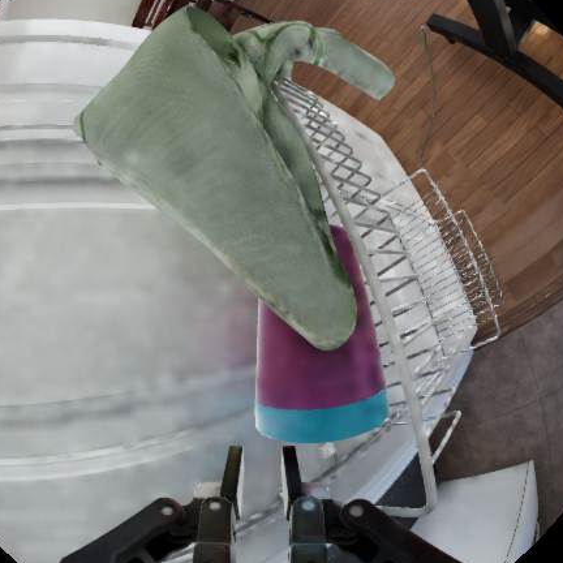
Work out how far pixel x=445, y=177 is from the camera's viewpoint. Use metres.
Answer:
0.725m
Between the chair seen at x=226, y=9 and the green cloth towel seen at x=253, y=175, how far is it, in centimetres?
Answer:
180.8cm
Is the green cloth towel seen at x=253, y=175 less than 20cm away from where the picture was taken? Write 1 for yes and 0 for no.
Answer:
1
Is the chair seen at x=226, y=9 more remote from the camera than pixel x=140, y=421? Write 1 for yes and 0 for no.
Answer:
1
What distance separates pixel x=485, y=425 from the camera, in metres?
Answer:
0.622m
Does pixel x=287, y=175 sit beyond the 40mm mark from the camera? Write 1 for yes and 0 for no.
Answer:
1
